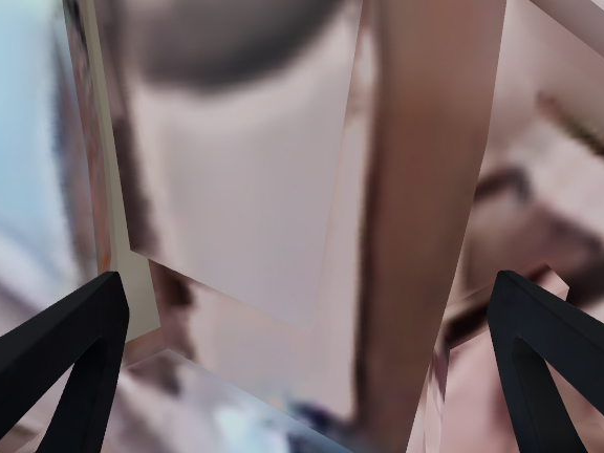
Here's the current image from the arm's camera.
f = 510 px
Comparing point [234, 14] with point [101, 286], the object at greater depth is point [101, 286].
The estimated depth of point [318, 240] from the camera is 4in.
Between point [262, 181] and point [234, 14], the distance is 1in.
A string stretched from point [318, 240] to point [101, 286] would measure 2in.
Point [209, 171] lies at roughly 4in from the camera.
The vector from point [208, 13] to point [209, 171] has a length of 1in.
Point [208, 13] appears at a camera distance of 3in.
